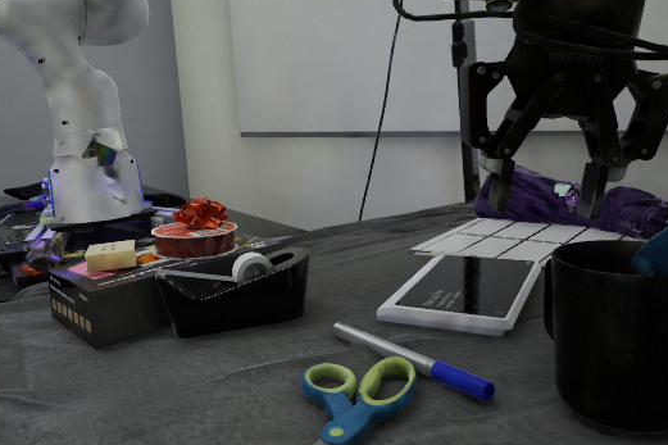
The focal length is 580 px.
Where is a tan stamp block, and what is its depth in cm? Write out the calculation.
Position in the image: (105, 258)
Endpoints: (85, 261), (137, 254)
Span in pixels = sqrt((137 - 85)^2 + (261 - 254)^2) = 52 px
True span ≈ 5.7 cm
Depth = focal length * true span / span in pixels = 580 * 5.7 / 52 = 63.6 cm
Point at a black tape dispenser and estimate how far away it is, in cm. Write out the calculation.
Position in the image: (253, 302)
Endpoints: (165, 304), (307, 280)
Span in pixels = sqrt((307 - 165)^2 + (304 - 280)^2) = 144 px
True span ≈ 14.4 cm
Depth = focal length * true span / span in pixels = 580 * 14.4 / 144 = 58.0 cm
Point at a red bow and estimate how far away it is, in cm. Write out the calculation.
Position in the image: (198, 214)
Endpoints: (171, 213), (226, 213)
Span in pixels = 226 - 171 = 55 px
True span ≈ 6.4 cm
Depth = focal length * true span / span in pixels = 580 * 6.4 / 55 = 67.5 cm
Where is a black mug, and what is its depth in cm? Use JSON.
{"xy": [598, 327], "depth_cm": 35.1}
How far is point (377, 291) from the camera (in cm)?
66.0
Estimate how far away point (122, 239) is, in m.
0.990
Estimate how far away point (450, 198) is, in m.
1.251
